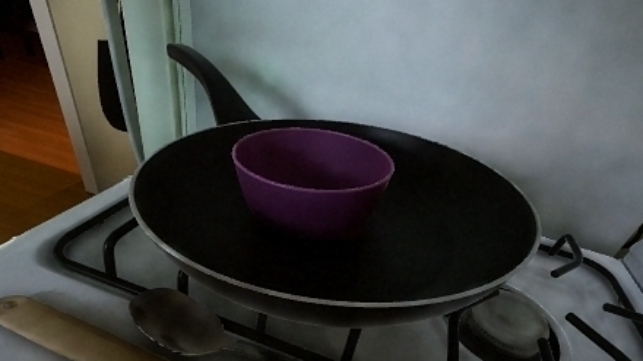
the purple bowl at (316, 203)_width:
10 cm.
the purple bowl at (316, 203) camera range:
21 cm.
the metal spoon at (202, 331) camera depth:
21 cm.
